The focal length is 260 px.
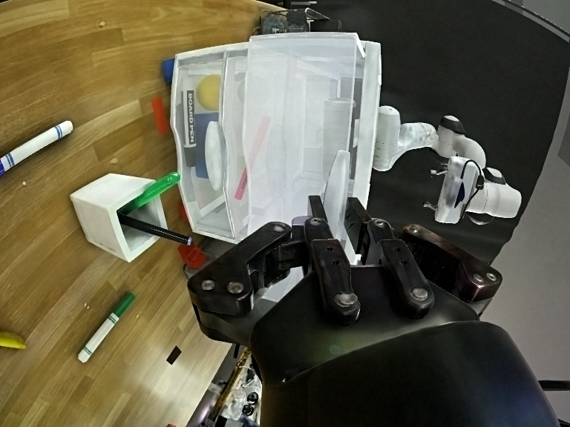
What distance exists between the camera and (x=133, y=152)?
30.8 cm

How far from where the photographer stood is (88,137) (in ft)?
0.770

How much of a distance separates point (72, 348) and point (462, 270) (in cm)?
42.3

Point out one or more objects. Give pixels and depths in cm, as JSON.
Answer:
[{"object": "white marker", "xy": [29, 150], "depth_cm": 15.6}, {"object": "white pen holder", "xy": [98, 202], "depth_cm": 20.6}, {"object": "black marker", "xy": [164, 234], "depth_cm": 26.1}]

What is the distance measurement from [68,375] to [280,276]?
1.217ft

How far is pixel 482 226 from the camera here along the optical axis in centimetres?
121.4

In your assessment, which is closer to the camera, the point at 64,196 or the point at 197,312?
the point at 197,312

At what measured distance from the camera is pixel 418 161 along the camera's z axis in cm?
118.2

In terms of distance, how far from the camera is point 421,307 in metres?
0.069

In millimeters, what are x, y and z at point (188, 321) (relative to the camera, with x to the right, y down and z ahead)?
(-211, 235, 496)

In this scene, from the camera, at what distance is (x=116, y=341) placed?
0.309m

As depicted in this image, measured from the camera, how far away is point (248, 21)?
0.480 m

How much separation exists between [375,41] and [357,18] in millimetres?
132

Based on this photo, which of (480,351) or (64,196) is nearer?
(480,351)

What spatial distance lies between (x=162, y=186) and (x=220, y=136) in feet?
0.317

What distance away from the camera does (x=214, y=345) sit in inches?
24.53

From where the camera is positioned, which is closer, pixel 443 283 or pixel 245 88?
pixel 443 283

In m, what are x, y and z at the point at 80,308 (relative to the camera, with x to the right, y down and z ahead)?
(-0.273, 0.127, 0.248)
